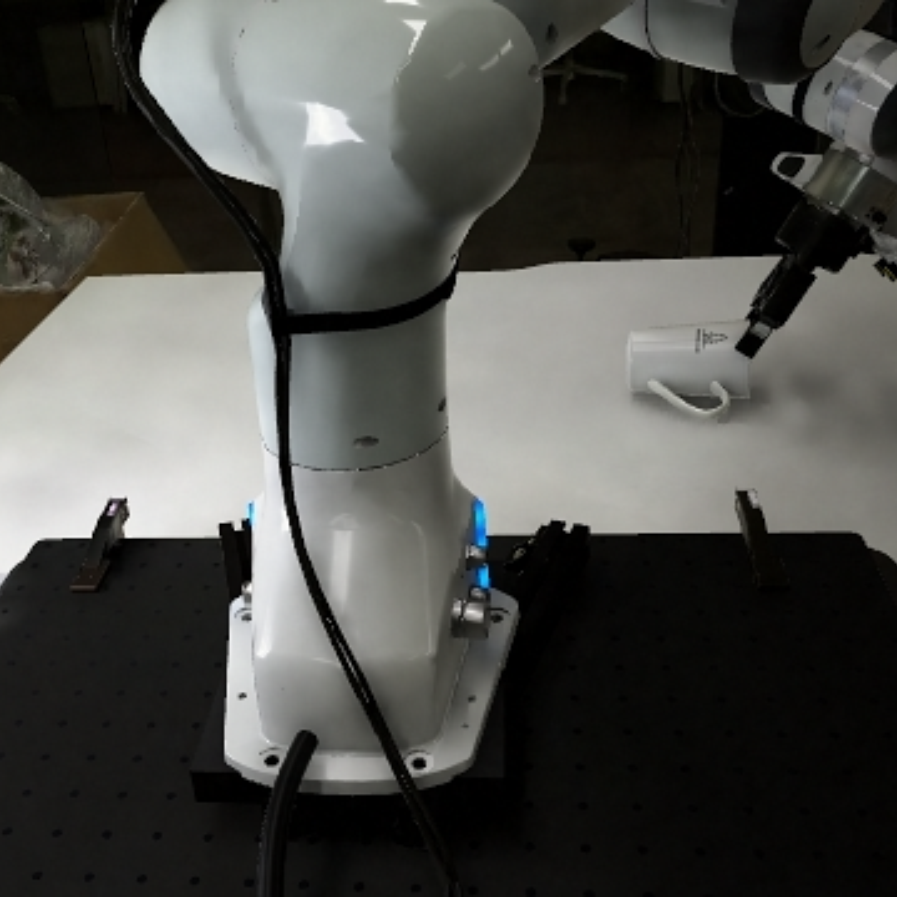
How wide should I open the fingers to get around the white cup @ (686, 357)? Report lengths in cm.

approximately 12.8 cm

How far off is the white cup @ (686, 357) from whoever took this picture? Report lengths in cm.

approximately 117.8 cm

